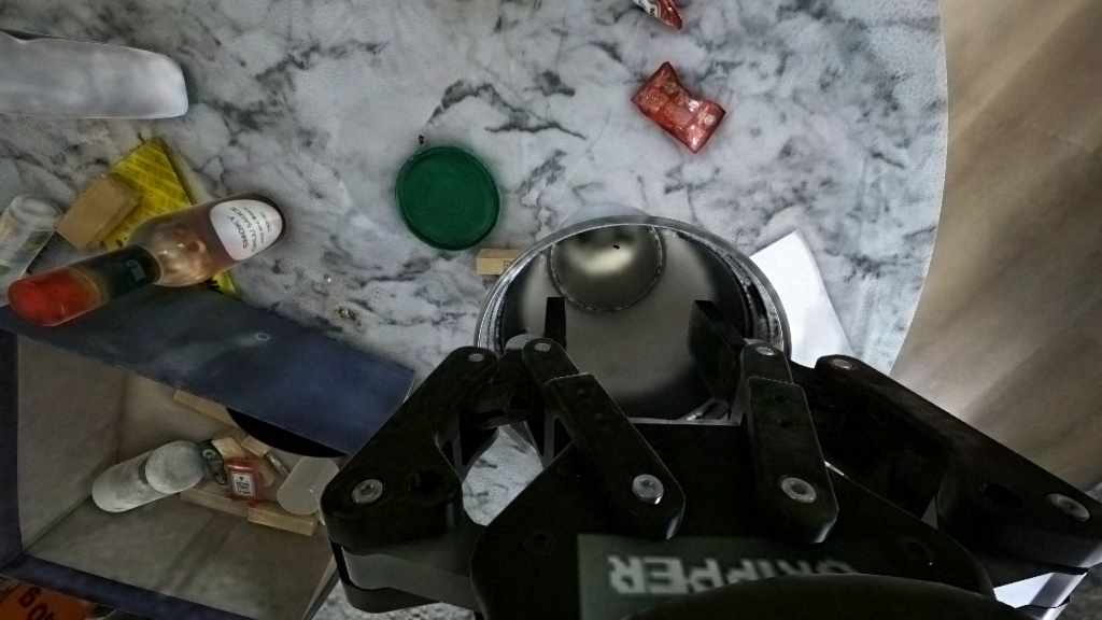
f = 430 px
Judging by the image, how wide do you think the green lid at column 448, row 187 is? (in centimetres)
8.9 centimetres, roughly.
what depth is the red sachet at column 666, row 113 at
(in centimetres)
Around 31.8 centimetres.
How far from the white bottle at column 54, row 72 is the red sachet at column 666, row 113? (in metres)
~0.369 metres
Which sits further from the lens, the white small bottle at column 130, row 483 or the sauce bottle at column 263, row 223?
The white small bottle.
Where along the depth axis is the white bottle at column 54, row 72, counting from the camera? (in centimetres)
Roughly 23.7 centimetres from the viewpoint.
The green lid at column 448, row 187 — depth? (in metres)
About 0.351 metres from the camera.
